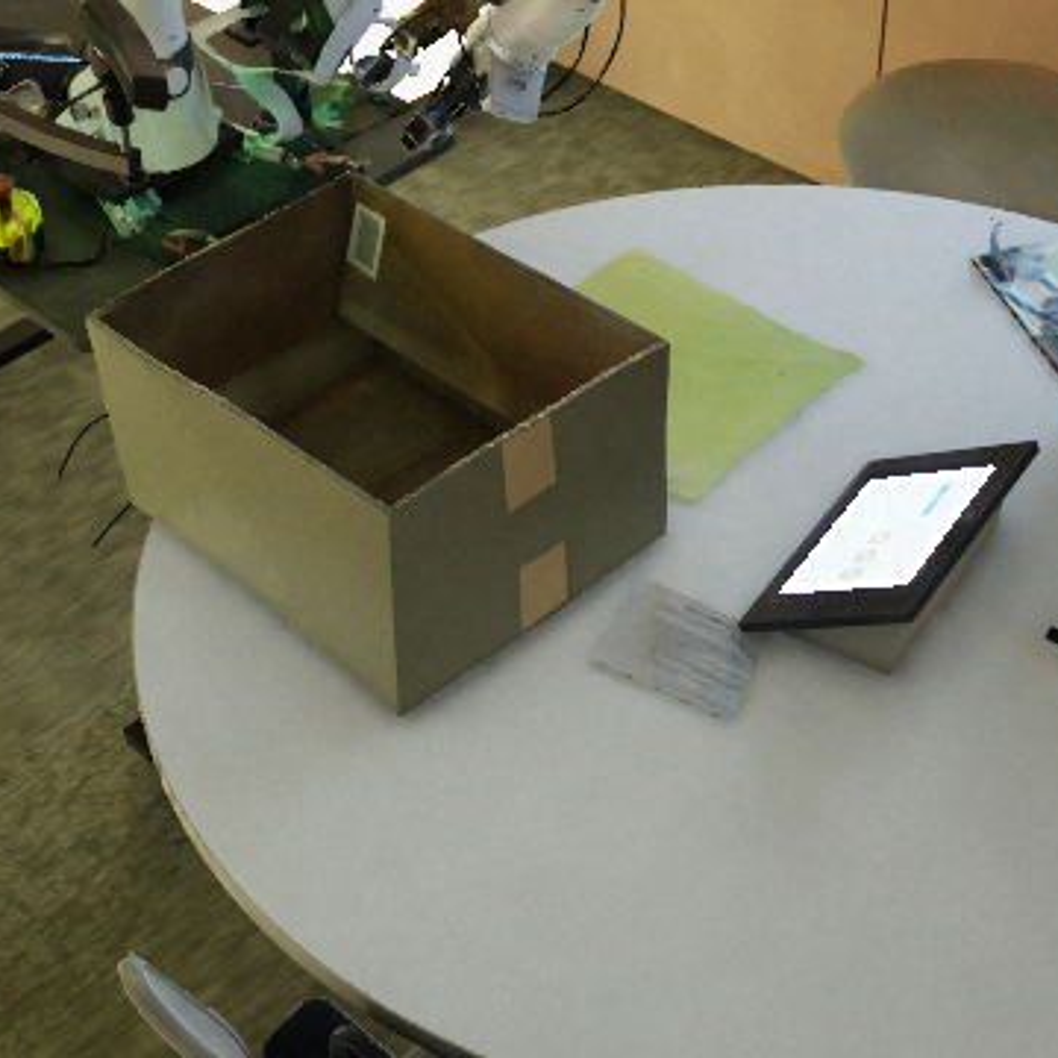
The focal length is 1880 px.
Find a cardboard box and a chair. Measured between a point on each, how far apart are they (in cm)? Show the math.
Cardboard box: pixel (380, 412), depth ≈ 212.2 cm
Chair: pixel (192, 1021), depth ≈ 141.6 cm
Difference across the image ≈ 51.2 cm
Depth difference = 212.2 − 141.6 = 70.6 cm
Straight-line distance = √(difference across the image² + depth difference²) = √(51.2² + 70.6²) = 87.2 cm
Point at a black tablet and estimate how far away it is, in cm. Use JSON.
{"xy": [924, 501], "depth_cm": 187.6}
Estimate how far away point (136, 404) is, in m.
1.883
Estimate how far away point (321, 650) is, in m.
1.866
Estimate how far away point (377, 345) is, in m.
2.185
